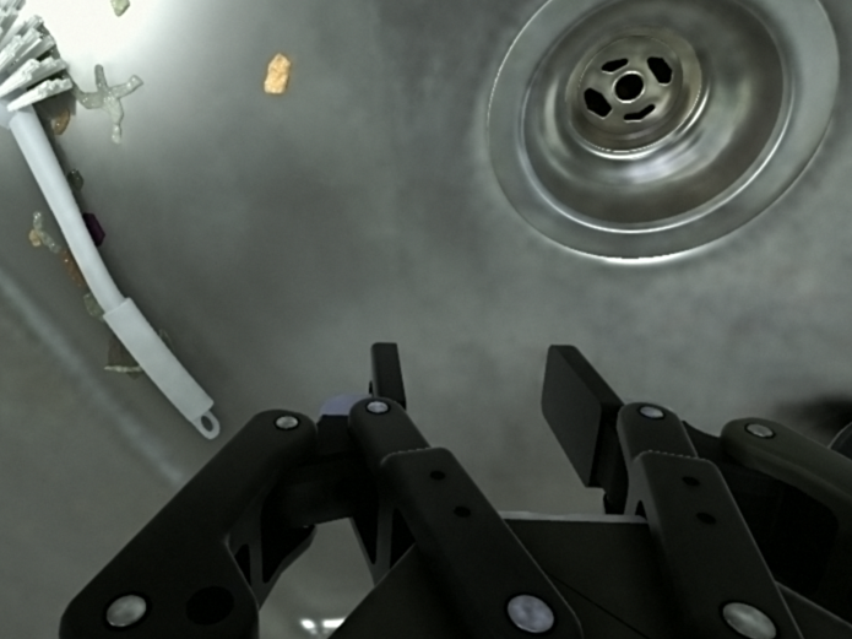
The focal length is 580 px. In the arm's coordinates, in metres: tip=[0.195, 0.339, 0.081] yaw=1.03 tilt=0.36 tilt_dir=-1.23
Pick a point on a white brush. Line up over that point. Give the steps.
White brush: pixel (10, 99)
Going straight down, the gripper lands at: (490, 226)
Error right in the image: about -0.202 m
Error up in the image: about 0.042 m
Image right, in the arm's axes = (cos(yaw), sin(yaw)) = (cos(1.03), sin(1.03)) = (0.515, 0.857)
Image up, in the arm's axes = (-sin(yaw), cos(yaw)) = (-0.857, 0.515)
Move = error right * image right + error up * image up = -0.202 * (0.515, 0.857) + 0.042 * (-0.857, 0.515) = (-0.140, -0.151) m
New position = tip + move = (0.195, 0.339) + (-0.140, -0.151) = (0.055, 0.188) m
Length of the move = sqrt((-0.140)^2 + (-0.151)^2) = 0.206 m
Lined up before moving (within 0.02 m)? 0.206 >= 0.02, so no
